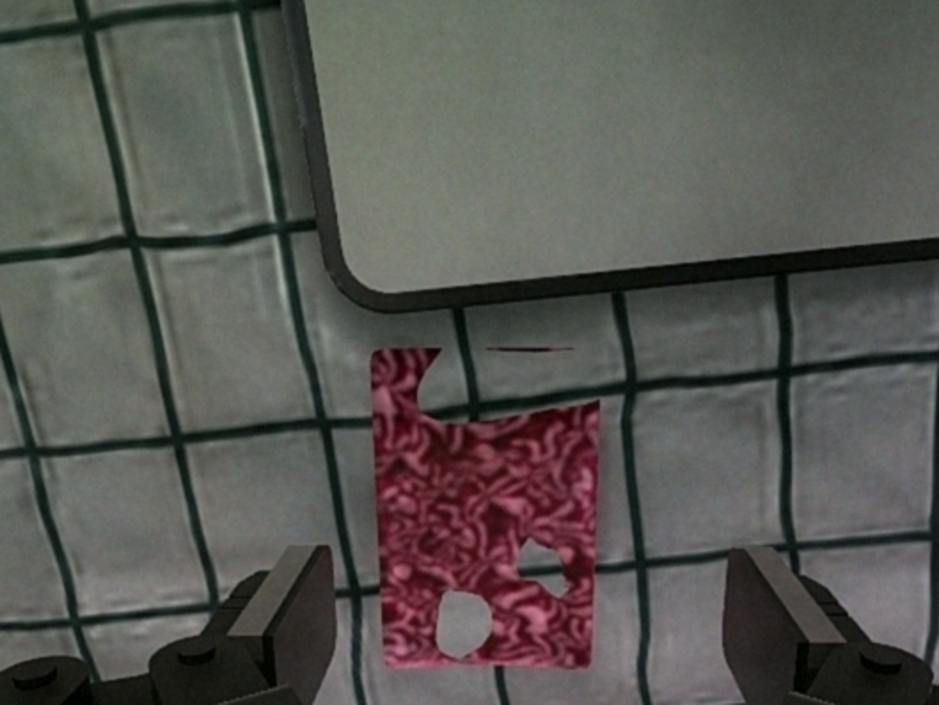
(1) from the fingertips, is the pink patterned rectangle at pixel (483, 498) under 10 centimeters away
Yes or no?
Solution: Yes.
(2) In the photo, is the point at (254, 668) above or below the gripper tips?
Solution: Below.
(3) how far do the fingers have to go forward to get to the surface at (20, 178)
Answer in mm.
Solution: Approximately 59 millimeters.
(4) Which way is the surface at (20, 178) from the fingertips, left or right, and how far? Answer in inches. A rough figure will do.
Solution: 5 inches left.
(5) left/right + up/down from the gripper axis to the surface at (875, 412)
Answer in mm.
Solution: 86 millimeters right, 20 millimeters up.
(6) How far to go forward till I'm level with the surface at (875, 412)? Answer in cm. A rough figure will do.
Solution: Approximately 6 centimeters.
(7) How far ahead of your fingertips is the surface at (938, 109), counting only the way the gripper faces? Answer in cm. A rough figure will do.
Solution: Approximately 6 centimeters.
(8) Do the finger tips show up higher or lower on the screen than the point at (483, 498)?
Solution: Lower.
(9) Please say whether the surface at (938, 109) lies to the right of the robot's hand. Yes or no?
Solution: Yes.
